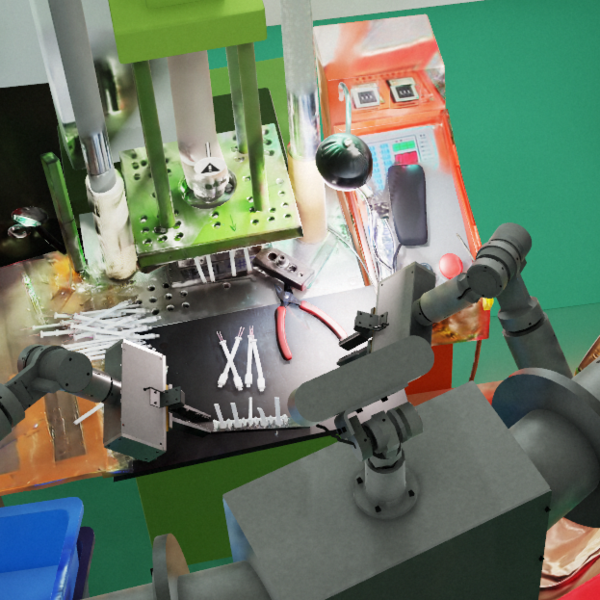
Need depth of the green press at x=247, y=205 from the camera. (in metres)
2.62m

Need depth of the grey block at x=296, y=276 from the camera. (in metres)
2.68m

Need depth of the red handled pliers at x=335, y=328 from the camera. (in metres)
2.64m

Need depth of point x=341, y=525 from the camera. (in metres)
1.80m

